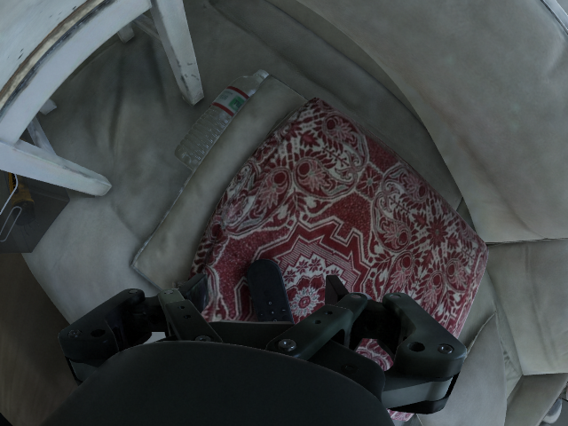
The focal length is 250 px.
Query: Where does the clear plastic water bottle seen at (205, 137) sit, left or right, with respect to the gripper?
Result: Left
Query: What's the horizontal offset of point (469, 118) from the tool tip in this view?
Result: Right: 0.240 metres
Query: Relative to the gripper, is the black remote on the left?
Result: Yep
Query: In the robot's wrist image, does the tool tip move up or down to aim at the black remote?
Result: Down
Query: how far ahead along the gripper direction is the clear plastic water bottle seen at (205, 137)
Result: Around 0.167 metres
